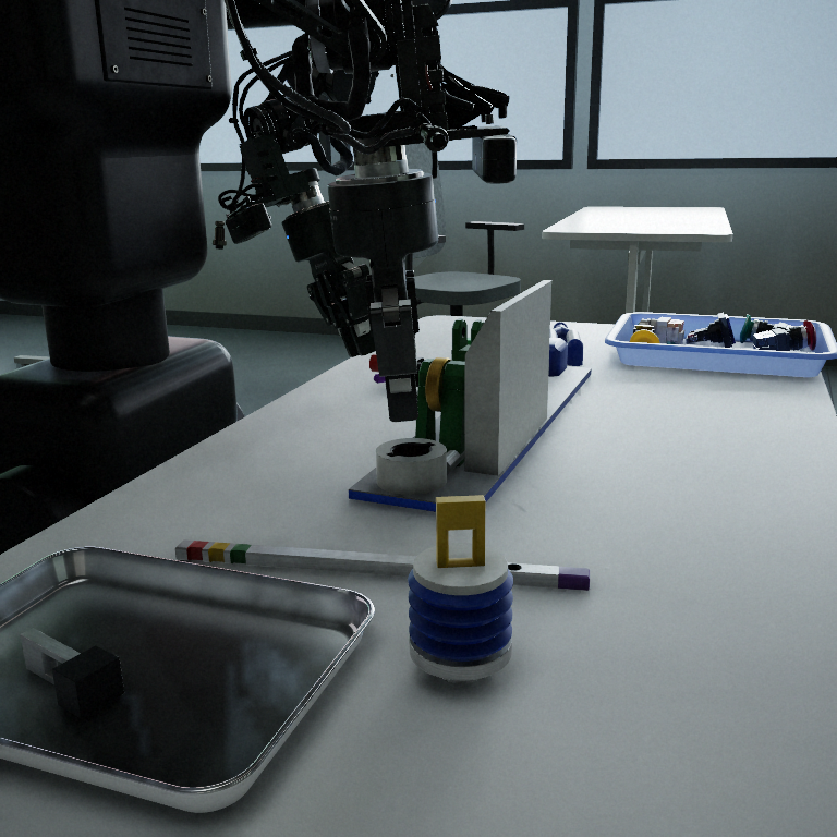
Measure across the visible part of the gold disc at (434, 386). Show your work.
Physical size ≈ 4.6 cm
Opposite edges: (430, 409), (440, 357)
Size in the image = √((440 − 430)² + (409 − 357)²) = 53 px
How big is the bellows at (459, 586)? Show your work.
Physical size ≈ 9.7 cm
Opposite edges: (458, 495), (462, 683)
Size in the image = √((462 − 458)² + (683 − 495)²) = 188 px
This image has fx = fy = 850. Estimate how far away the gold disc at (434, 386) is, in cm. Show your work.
Distance = focal length × physical size / size in the image = 850 × 4.6 / 53 = 73.8 cm
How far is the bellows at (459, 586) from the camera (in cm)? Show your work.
Distance = focal length × physical size / size in the image = 850 × 9.7 / 188 = 43.9 cm
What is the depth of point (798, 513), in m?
0.658
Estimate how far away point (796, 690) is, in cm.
44.7
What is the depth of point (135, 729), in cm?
42.2
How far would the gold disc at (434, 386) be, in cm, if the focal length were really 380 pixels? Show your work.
Distance = focal length × physical size / size in the image = 380 × 4.6 / 53 = 33.0 cm
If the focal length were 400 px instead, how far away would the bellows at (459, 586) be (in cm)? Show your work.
Distance = focal length × physical size / size in the image = 400 × 9.7 / 188 = 20.6 cm
